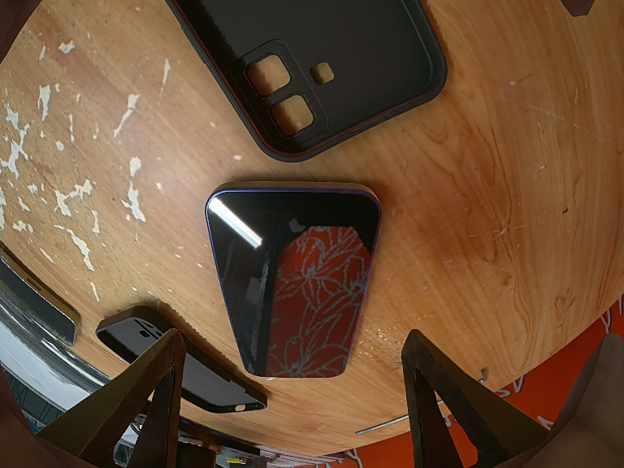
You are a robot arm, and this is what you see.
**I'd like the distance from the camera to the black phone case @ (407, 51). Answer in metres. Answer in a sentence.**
Looking through the camera, the black phone case @ (407, 51) is about 0.079 metres away.

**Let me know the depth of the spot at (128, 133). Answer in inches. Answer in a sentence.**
The depth of the spot at (128, 133) is 3.6 inches.

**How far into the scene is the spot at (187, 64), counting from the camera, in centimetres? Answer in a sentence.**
The distance between the lens and the spot at (187, 64) is 8.1 centimetres.

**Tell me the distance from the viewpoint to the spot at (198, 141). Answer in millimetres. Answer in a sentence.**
From where the picture was taken, the spot at (198, 141) is about 98 millimetres away.

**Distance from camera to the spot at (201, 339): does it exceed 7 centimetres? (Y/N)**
Y

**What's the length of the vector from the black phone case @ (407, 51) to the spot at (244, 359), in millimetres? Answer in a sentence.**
Taking depth into account, the black phone case @ (407, 51) and the spot at (244, 359) are 190 millimetres apart.

